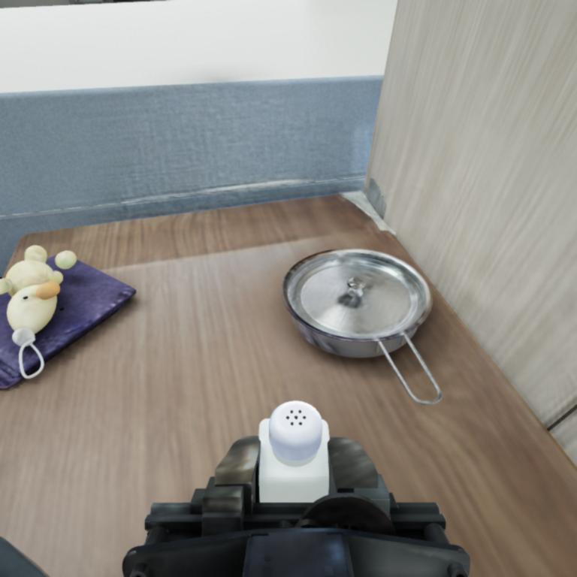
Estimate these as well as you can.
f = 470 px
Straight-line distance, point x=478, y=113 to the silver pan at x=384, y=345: 157 mm.
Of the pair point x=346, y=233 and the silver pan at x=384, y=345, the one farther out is point x=346, y=233.
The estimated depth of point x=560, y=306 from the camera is 248 mm.
